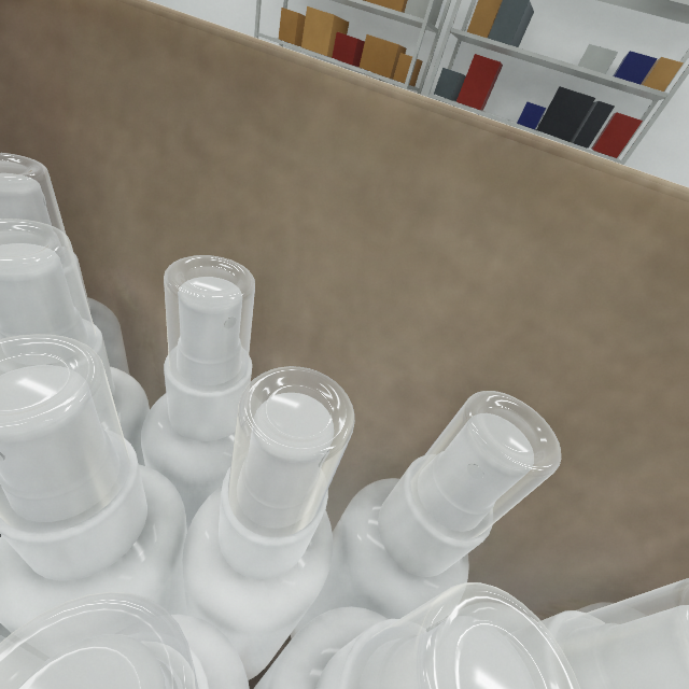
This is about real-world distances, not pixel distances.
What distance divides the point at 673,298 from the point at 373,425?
85mm

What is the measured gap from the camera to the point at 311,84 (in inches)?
3.02

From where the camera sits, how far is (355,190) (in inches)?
3.31

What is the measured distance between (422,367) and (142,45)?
112 mm

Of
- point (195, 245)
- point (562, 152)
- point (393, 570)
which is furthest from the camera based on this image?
point (195, 245)

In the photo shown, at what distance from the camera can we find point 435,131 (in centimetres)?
7.2

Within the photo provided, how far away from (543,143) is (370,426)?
0.302 feet

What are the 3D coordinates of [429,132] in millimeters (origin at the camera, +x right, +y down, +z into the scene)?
(18, -44, 72)

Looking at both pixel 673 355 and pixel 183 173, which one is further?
pixel 183 173

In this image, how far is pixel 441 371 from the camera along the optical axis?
0.325 feet

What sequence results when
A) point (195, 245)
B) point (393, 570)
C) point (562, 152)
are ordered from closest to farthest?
point (562, 152) → point (393, 570) → point (195, 245)

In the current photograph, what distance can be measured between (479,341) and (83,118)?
0.136m

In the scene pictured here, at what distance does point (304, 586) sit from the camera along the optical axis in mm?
83

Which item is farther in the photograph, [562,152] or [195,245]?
[195,245]

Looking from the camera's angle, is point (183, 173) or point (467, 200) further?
point (183, 173)

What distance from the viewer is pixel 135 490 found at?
0.071m

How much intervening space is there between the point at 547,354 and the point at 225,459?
91mm

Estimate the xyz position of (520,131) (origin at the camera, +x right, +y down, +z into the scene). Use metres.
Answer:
(0.034, -0.041, 0.066)

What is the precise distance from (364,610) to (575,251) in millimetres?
95

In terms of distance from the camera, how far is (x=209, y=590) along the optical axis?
0.079 m

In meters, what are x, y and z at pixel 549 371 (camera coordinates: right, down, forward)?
(0.051, 0.007, 0.086)

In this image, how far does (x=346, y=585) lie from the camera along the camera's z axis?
96mm

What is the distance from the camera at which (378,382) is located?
11.1 cm
